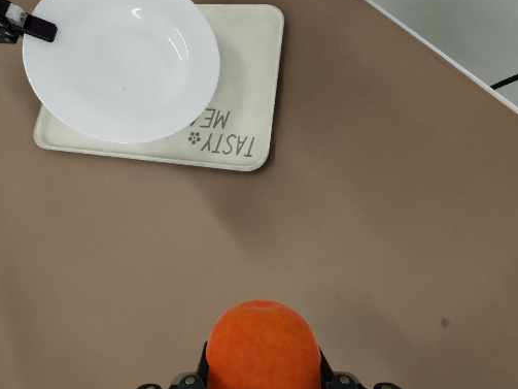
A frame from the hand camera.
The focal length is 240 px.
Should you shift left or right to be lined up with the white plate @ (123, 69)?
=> left
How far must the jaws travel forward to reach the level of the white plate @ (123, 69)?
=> 11.0 cm
